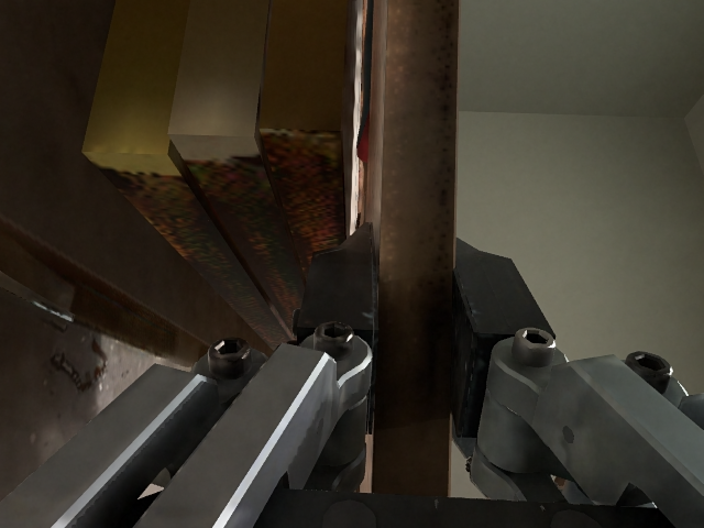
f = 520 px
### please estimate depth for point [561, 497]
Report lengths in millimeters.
Point [561, 497] has a depth from the camera of 68 millimeters.

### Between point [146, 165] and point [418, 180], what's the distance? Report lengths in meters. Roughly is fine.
The actual distance between point [146, 165] and point [418, 180] is close to 0.07 meters.

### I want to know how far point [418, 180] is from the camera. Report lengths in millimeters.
Point [418, 180] is at a depth of 95 millimeters.

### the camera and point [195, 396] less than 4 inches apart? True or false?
True.

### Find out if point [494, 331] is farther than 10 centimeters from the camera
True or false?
False.

